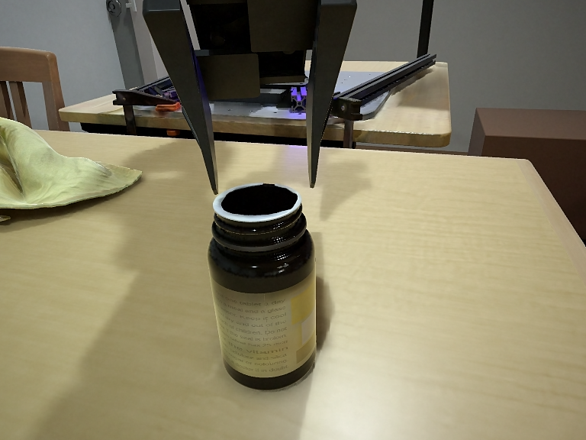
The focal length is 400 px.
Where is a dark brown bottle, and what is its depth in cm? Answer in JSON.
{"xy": [258, 282], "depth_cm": 15.4}
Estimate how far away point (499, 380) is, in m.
0.187
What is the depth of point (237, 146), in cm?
52.0
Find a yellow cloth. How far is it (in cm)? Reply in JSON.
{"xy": [25, 151], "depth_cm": 38.1}
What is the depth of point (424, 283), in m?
0.253
